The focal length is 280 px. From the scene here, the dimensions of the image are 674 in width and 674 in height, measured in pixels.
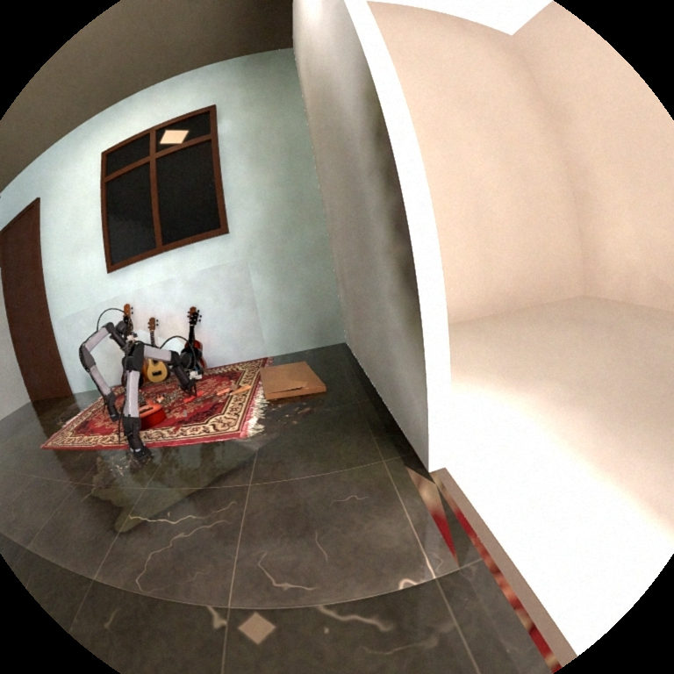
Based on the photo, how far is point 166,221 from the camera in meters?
1.700

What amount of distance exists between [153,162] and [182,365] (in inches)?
66.75

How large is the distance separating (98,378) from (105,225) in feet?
4.451

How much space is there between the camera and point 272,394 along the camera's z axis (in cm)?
127.8

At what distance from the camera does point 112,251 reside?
1.672 meters

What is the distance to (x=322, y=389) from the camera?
128.2cm

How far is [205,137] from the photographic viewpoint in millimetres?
1565

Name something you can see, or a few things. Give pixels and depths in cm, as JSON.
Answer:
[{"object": "brown cardboard box", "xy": [299, 381], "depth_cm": 137.9}]

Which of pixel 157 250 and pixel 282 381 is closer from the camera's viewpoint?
pixel 282 381

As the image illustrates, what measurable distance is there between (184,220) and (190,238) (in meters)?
0.163

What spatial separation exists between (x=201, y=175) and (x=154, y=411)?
167.9 centimetres

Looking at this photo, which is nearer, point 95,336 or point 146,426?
point 146,426

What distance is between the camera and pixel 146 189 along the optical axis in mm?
1607

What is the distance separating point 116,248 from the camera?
167.4 cm

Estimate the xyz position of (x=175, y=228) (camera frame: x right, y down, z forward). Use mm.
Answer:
(-1214, -817, 1726)

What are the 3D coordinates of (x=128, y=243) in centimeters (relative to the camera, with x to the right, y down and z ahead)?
(-167.3, -75.0, 168.4)

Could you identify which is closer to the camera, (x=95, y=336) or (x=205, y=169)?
(x=95, y=336)

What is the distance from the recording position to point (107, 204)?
5.142 ft
